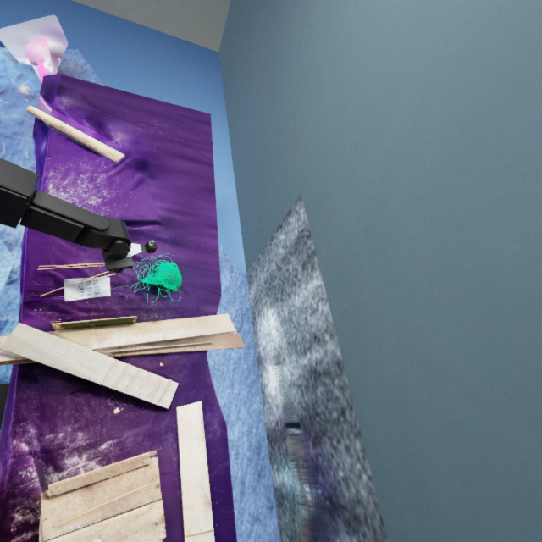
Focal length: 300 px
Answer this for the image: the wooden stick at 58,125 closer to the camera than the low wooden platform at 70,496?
no
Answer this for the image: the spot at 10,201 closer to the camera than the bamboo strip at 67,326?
yes
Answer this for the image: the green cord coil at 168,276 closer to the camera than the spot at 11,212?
no
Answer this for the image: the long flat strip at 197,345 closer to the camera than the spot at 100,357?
no
